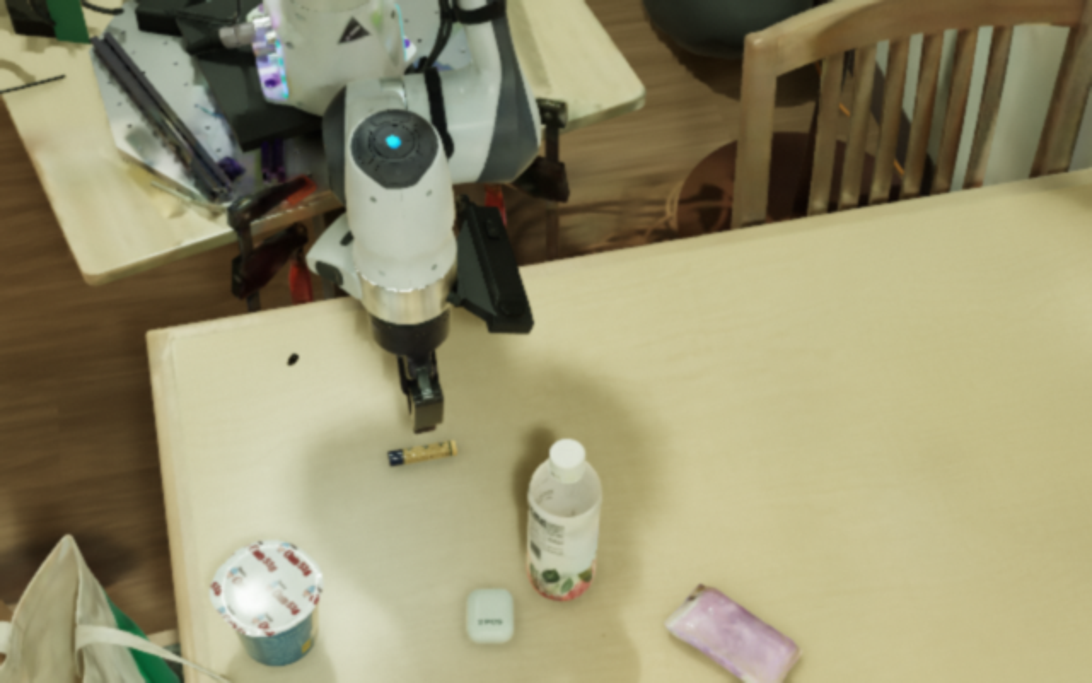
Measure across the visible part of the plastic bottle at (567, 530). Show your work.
Physical span ≈ 6.4 cm
Opposite edges: (527, 530), (598, 530)
Span in pixels = 598 − 527 = 71 px
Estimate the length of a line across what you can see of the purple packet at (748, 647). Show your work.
Physical span ≈ 11.6 cm
Opposite edges: (682, 603), (786, 672)
Span in pixels = √((786 − 682)² + (672 − 603)²) = 125 px
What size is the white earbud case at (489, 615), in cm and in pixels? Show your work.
Physical span ≈ 5.1 cm
Opposite edges: (489, 589), (489, 643)
Span in pixels = 643 − 589 = 54 px
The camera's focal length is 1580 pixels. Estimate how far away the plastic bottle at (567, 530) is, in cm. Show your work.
Depth = focal length × physical span / span in pixels = 1580 × 6.4 / 71 = 142.4 cm
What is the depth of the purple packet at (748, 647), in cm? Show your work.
Depth = focal length × physical span / span in pixels = 1580 × 11.6 / 125 = 146.6 cm
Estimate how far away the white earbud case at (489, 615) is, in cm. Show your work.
Depth = focal length × physical span / span in pixels = 1580 × 5.1 / 54 = 149.2 cm
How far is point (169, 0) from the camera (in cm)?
189.6
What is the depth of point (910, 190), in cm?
208.9
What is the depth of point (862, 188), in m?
2.87
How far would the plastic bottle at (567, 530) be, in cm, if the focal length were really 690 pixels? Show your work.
Depth = focal length × physical span / span in pixels = 690 × 6.4 / 71 = 62.2 cm
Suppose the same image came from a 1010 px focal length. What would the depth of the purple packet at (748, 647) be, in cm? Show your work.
Depth = focal length × physical span / span in pixels = 1010 × 11.6 / 125 = 93.7 cm
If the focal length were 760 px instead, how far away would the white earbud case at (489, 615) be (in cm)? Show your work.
Depth = focal length × physical span / span in pixels = 760 × 5.1 / 54 = 71.8 cm
